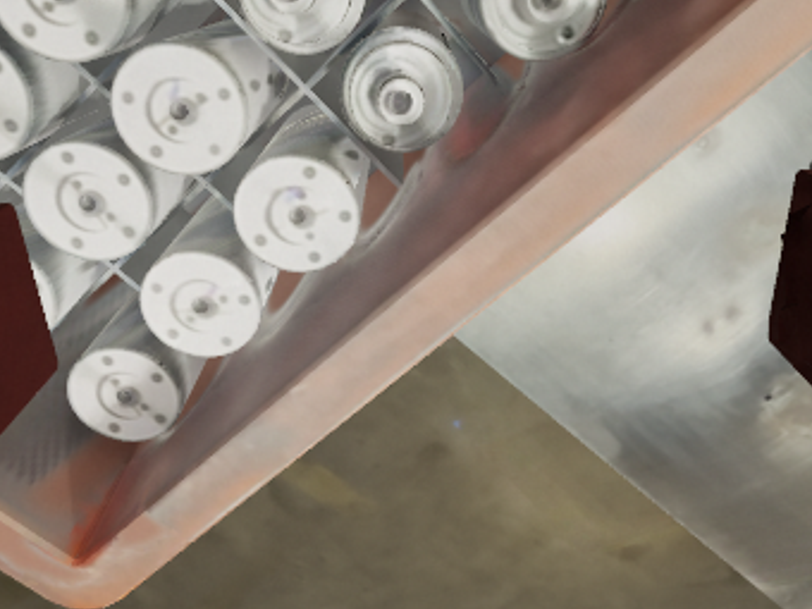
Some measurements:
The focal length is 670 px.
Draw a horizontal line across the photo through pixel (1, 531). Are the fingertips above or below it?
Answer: above
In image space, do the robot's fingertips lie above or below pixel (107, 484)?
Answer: above
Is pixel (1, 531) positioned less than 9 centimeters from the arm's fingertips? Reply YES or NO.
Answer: NO
